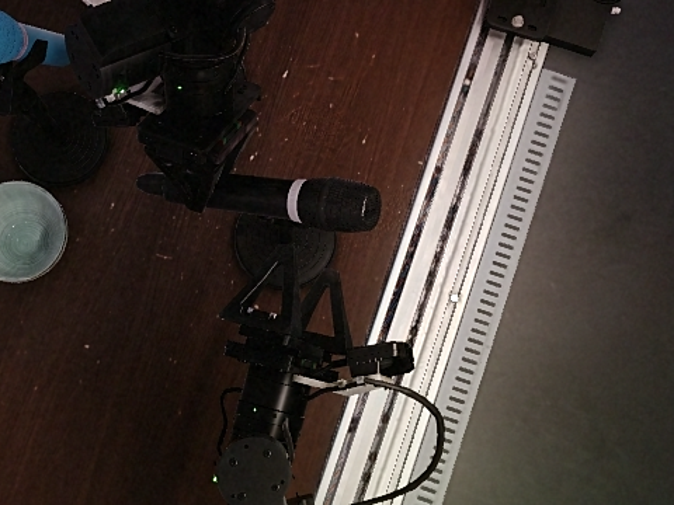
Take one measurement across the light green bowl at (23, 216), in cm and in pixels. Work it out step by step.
Physical size ≈ 11.1 cm
Opposite edges: (15, 181), (15, 283)
Size in pixels = 283 - 181 = 102 px
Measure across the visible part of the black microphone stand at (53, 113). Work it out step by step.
Physical size ≈ 9.3 cm
Opposite edges: (12, 142), (80, 95)
Size in pixels = sqrt((80 - 12)^2 + (142 - 95)^2) = 83 px
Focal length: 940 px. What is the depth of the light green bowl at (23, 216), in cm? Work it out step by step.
Depth = focal length * physical size / size in pixels = 940 * 11.1 / 102 = 102.3 cm
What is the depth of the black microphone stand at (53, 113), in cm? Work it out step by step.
Depth = focal length * physical size / size in pixels = 940 * 9.3 / 83 = 105.3 cm
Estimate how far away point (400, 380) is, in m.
1.032
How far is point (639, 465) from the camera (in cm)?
100.5
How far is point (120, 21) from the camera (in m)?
0.654
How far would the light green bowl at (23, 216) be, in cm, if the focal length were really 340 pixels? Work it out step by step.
Depth = focal length * physical size / size in pixels = 340 * 11.1 / 102 = 37.0 cm
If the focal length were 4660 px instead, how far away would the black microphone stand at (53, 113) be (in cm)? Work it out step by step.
Depth = focal length * physical size / size in pixels = 4660 * 9.3 / 83 = 522.1 cm
